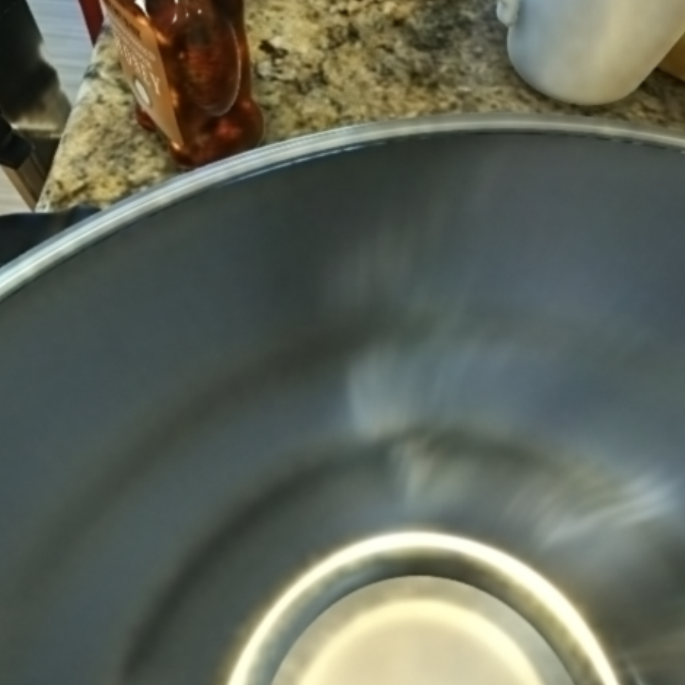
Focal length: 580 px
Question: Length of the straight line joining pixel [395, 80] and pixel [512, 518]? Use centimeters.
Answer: ~24.1 cm.

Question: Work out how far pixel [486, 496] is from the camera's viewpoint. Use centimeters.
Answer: ~16.4 cm.

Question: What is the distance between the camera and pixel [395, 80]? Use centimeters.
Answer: ~31.0 cm.

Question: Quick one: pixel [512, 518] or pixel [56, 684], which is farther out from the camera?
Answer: Pixel [512, 518].

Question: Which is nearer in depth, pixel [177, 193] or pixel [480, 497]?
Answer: Pixel [177, 193].

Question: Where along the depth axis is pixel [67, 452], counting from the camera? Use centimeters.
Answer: ~8.4 cm.

